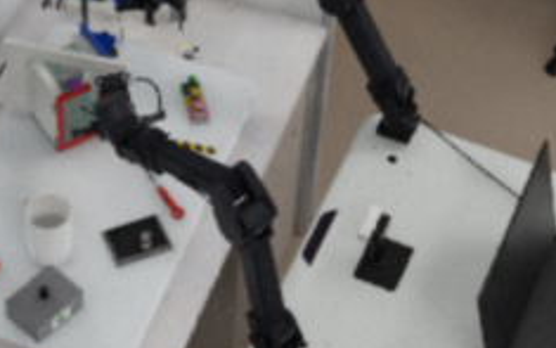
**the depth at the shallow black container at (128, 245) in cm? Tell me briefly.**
It's roughly 356 centimeters from the lens.

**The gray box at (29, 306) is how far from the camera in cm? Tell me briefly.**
That's 342 centimeters.

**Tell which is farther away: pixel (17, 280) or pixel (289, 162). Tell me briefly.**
Pixel (289, 162), I'd say.

